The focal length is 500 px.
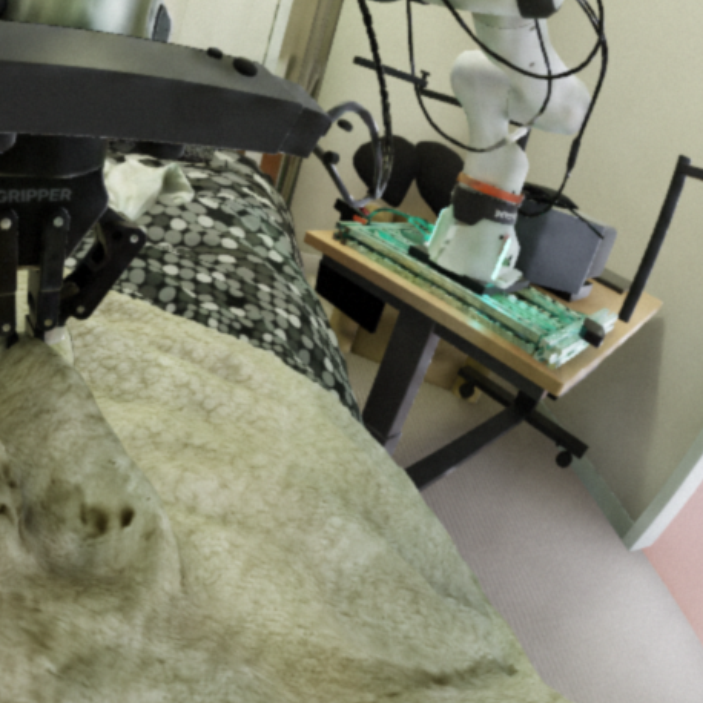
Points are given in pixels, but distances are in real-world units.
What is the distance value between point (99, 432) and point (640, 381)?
6.216ft

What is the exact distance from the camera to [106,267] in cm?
23.1

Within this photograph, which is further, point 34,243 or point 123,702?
point 34,243

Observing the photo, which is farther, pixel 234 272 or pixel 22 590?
pixel 234 272

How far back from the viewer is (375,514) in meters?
0.35

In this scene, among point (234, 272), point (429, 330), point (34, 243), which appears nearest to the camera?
point (34, 243)

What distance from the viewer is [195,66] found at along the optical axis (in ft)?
0.44

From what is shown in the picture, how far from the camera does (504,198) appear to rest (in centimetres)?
77.7

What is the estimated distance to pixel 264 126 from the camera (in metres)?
0.15

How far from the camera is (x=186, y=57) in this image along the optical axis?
0.447 feet

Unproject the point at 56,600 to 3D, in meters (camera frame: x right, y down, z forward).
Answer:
(-0.101, 0.093, 0.142)

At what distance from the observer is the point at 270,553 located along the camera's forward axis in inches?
9.57

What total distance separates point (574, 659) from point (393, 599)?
4.070ft

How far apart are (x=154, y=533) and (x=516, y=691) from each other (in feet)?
0.64

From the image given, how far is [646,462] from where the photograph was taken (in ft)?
5.15

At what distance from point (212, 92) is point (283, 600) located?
220 mm

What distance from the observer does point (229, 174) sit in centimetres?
119.2

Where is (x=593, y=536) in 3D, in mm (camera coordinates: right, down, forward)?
(873, 667, 1574)

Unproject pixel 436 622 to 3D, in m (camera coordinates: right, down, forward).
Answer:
(0.054, 0.162, 0.268)

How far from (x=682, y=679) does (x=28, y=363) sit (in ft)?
5.80

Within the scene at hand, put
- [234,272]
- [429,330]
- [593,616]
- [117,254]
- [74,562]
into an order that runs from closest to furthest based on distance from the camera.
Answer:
[74,562] → [117,254] → [234,272] → [429,330] → [593,616]

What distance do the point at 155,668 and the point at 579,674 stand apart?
1358 millimetres

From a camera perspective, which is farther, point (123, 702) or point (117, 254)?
point (117, 254)
